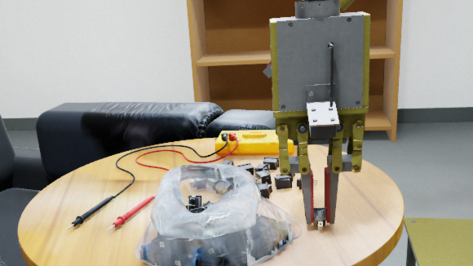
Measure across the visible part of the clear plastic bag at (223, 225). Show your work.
Actual size: about 13.8 cm
Edge pixels: (153, 202), (285, 246)
Apparent size = sqrt((285 - 153)^2 + (246 - 202)^2) = 139 px
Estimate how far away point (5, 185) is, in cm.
117.2
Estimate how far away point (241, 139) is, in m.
0.802
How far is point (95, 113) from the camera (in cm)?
103.4
